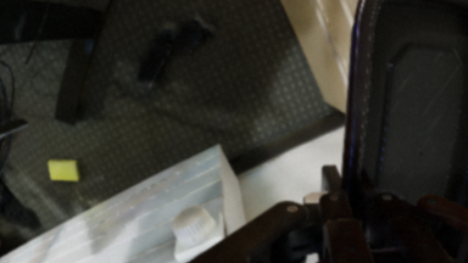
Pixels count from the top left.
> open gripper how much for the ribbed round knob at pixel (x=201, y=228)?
5.8 cm
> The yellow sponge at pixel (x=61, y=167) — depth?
90.0 cm
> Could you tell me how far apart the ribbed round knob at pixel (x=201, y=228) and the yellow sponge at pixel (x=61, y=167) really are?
78.8 cm
